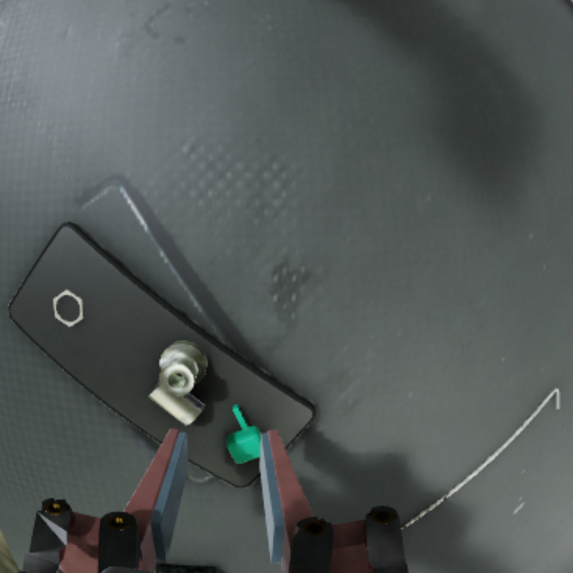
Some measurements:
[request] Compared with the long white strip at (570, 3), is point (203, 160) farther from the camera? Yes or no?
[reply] no
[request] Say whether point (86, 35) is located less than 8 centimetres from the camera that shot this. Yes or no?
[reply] no
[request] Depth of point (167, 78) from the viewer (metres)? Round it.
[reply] 0.17 metres
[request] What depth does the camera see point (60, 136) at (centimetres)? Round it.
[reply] 16 centimetres
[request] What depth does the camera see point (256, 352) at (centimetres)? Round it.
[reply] 19 centimetres
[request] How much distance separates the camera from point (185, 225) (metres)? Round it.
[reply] 0.18 metres
